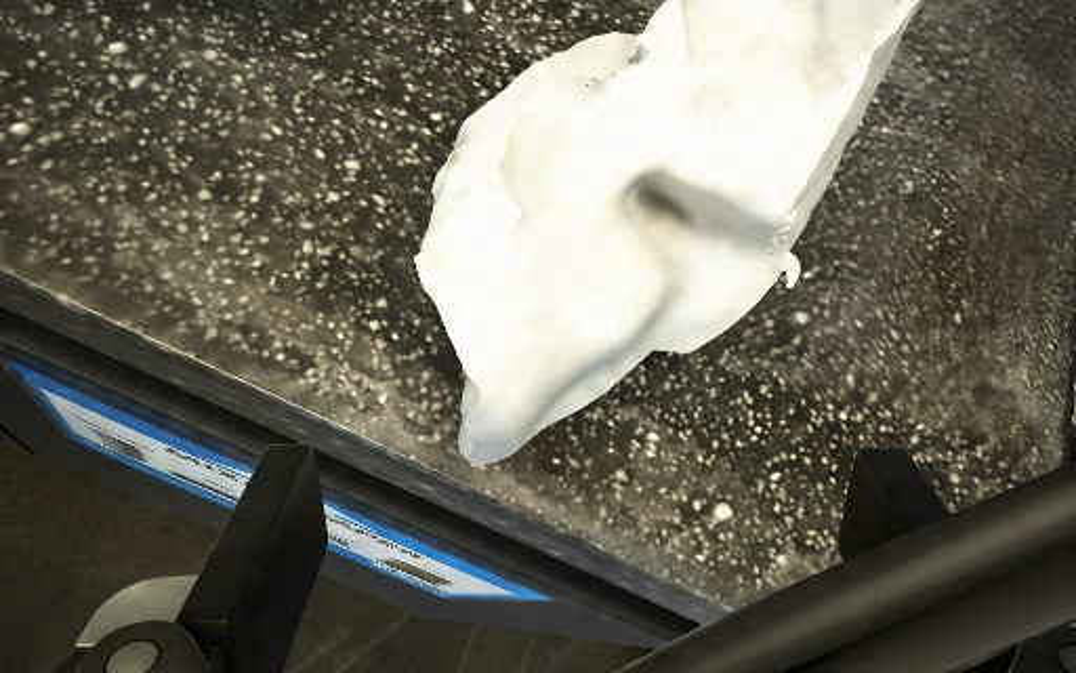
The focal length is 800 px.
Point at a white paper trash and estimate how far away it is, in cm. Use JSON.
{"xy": [557, 295], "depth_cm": 16.1}
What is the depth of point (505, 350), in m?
0.153
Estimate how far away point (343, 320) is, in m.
0.207
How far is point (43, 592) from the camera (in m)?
0.881
